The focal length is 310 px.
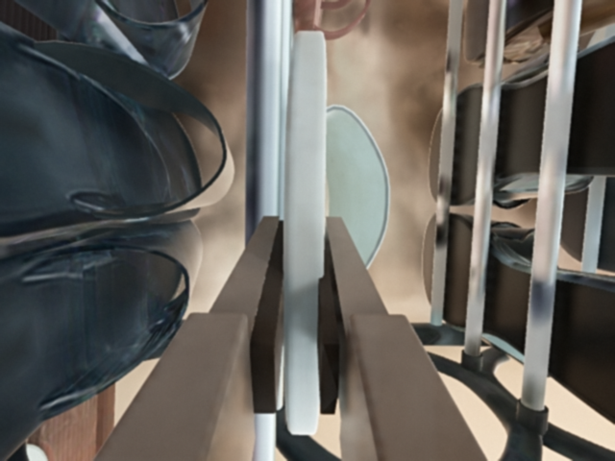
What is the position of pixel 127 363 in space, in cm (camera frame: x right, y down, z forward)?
(-11.3, 8.4, 19.7)

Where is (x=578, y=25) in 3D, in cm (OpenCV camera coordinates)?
(13.0, -9.9, 15.1)

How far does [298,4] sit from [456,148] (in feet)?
0.559

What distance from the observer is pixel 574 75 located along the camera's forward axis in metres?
0.154

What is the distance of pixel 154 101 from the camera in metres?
0.258

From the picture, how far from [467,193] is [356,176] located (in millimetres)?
99

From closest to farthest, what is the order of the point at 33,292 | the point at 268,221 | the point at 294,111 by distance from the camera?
the point at 294,111
the point at 268,221
the point at 33,292

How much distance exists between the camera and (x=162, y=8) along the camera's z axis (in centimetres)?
26.0

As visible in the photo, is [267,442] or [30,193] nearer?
[267,442]

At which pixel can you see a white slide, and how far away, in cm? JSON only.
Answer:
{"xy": [337, 141], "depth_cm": 22.7}

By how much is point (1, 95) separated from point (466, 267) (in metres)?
0.290

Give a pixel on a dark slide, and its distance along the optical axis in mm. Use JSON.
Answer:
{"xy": [142, 166], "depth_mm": 233}

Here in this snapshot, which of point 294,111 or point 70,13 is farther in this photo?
point 70,13

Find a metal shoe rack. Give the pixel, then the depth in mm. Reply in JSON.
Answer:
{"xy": [537, 429], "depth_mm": 166}

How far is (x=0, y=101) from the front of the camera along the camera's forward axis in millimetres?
121

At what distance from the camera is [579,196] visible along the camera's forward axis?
0.308 m

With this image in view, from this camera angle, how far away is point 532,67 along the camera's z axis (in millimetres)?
205

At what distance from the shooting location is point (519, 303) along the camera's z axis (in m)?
0.192

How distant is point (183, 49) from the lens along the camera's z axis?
227 millimetres

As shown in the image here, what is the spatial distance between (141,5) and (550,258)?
30.2 cm
